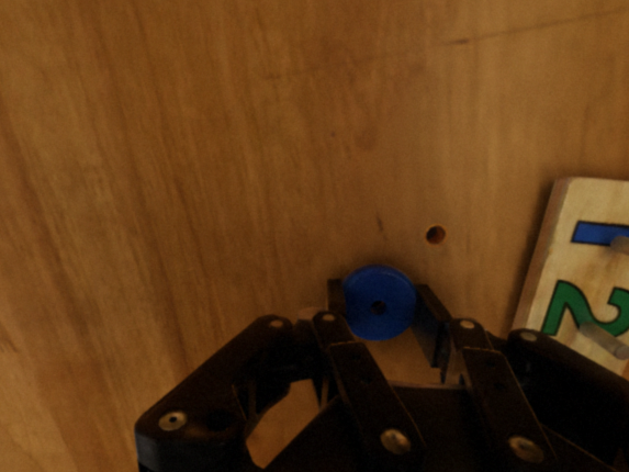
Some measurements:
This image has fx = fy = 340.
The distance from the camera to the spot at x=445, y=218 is 160 mm.
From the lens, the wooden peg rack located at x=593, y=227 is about 148 mm away.
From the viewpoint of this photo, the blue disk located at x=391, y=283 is 156 mm away.
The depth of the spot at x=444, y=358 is 128 mm.
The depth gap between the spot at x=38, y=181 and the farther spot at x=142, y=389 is 29 mm.
